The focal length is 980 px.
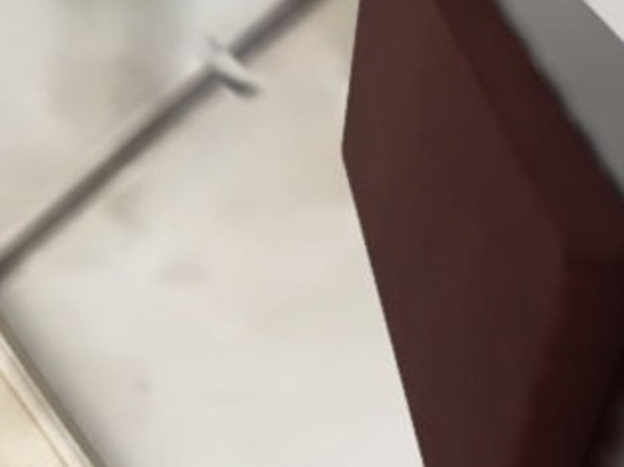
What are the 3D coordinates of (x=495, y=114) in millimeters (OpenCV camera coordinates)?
(8, -5, 45)

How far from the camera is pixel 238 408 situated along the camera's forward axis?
0.203 metres

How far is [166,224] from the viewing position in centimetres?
16.9

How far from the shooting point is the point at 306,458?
21.8 centimetres

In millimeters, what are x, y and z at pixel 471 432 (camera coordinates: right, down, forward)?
(7, 9, 49)

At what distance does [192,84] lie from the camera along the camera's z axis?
0.502 feet

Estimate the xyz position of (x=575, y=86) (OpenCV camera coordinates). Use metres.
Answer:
(0.012, -0.007, 0.045)

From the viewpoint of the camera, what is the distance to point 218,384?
0.197 m

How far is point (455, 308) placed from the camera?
51 mm

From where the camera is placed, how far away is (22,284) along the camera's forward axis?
0.170 m

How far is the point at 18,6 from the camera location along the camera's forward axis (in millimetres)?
137

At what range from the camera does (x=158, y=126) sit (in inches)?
6.15
